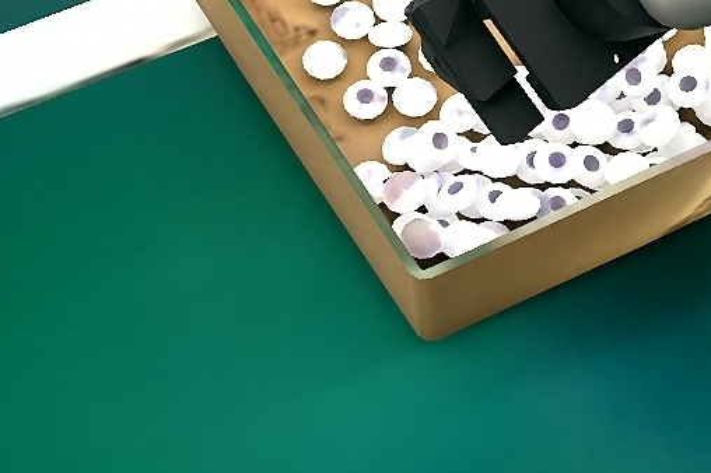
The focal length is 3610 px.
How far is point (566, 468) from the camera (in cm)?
149.1
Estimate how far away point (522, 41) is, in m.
1.360
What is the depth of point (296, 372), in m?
1.516
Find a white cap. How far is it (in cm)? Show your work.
Location: (371, 93)
Opposite edges: (343, 99), (387, 99)
Size in pixels = 387 - 343 = 44 px
Physical size: about 1.9 cm
Depth = focal length * physical size / size in pixels = 3610 * 1.9 / 44 = 155.9 cm
